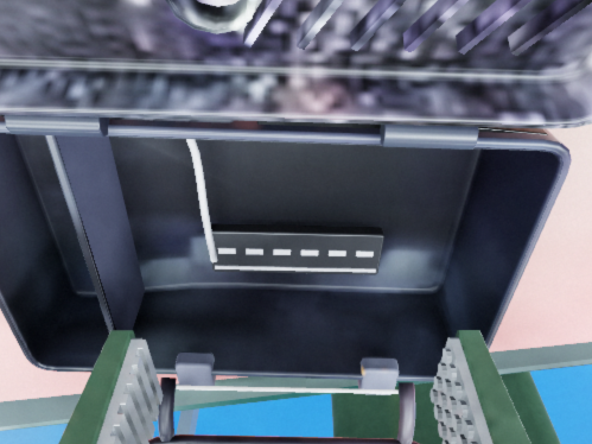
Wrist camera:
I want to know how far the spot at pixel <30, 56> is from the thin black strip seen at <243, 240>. about 7.2 cm
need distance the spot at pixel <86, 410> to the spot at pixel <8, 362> about 13.3 cm
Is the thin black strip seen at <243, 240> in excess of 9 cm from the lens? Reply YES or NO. YES
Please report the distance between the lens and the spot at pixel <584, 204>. about 14.3 cm
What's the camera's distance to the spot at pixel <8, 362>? about 19.5 cm
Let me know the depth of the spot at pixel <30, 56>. about 8.1 cm
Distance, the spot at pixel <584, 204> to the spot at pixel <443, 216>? about 4.4 cm
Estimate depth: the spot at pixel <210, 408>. about 159.2 cm
